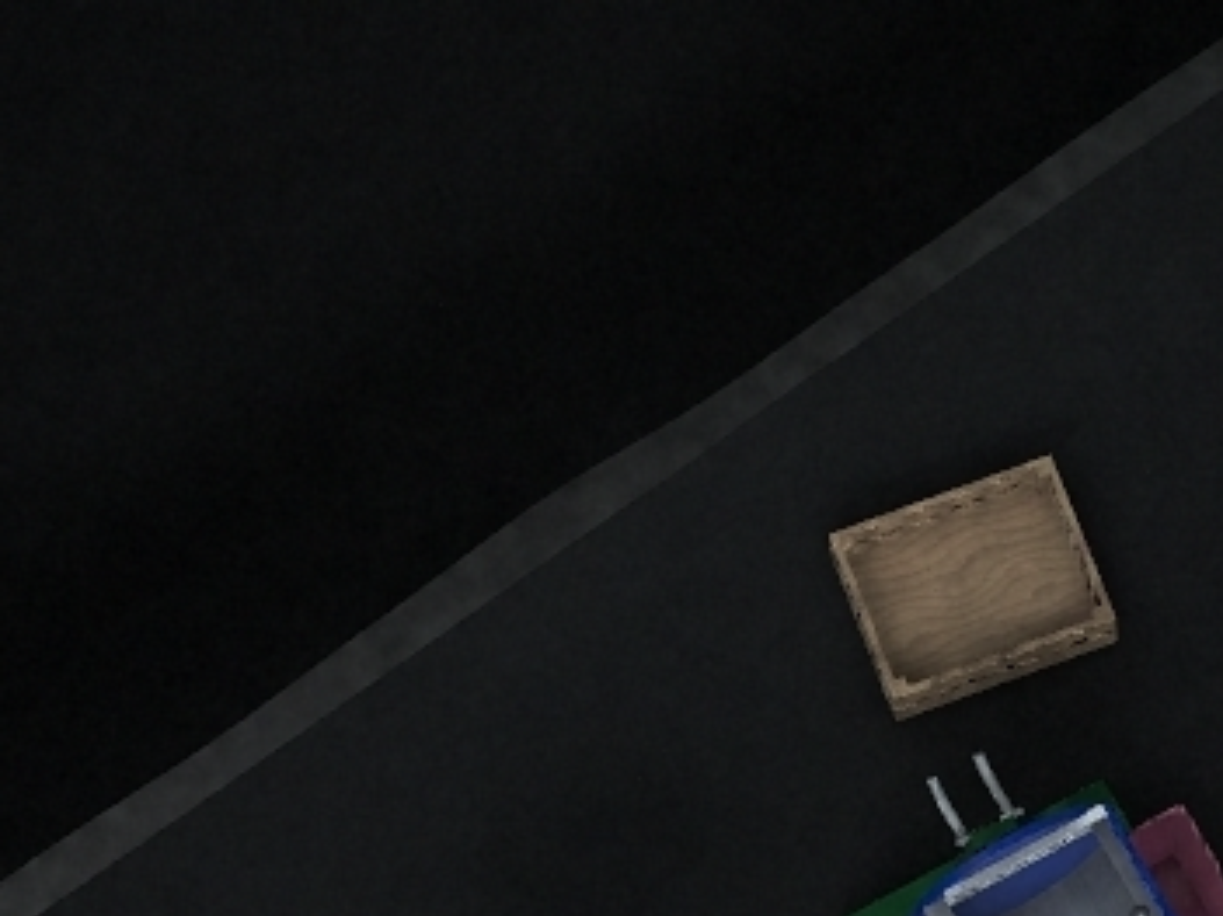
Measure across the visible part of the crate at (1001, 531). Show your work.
Physical span: about 9.3 cm
Opposite edges: (940, 495), (1007, 678)
Apparent span = sqrt((1007 - 940)^2 + (678 - 495)^2) = 195 px
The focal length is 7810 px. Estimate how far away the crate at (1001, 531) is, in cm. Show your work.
Depth = focal length * physical span / apparent span = 7810 * 9.3 / 195 = 372.5 cm
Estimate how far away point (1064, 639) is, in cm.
367.8
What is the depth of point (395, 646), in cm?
452.7
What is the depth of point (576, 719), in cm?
370.3
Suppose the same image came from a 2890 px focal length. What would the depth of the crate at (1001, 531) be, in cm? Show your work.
Depth = focal length * physical span / apparent span = 2890 * 9.3 / 195 = 137.8 cm
